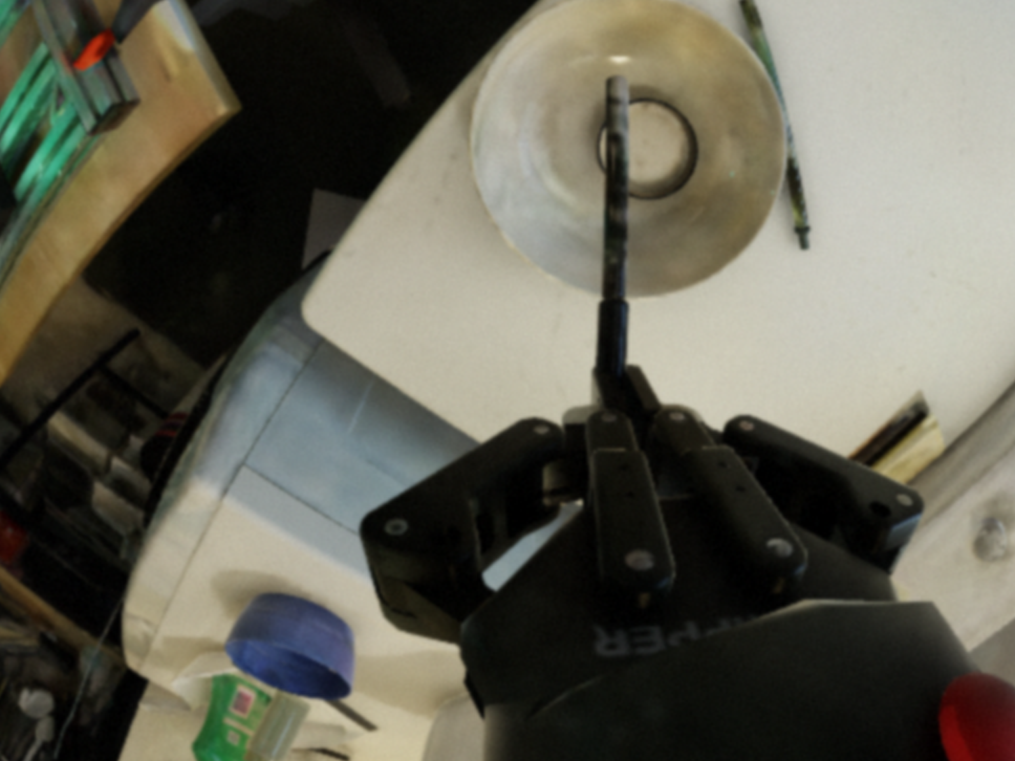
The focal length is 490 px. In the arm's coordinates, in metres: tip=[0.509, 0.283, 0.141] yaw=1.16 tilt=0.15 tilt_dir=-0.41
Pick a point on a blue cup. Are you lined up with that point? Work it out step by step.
Blue cup: at (296, 646)
Where the gripper would land: (581, 275)
Gap right in the picture ~ -0.191 m
Gap up in the picture ~ -0.216 m
Picture right, in the arm's axes = (cos(yaw), sin(yaw)) = (cos(1.16), sin(1.16)) = (0.399, 0.917)
Picture up, in the arm's axes = (-sin(yaw), cos(yaw)) = (-0.917, 0.399)
Move = gap right * picture right + gap up * picture up = -0.191 * (0.399, 0.917) + (-0.216) * (-0.917, 0.399) = (0.122, -0.261) m
Target = tip + move = (0.509, 0.283) + (0.122, -0.261) = (0.631, 0.022) m
Length of the move = sqrt(0.122**2 + (-0.261)**2) = 0.288 m
Lined up (within 0.02 m)? 0.288 >= 0.02, so no
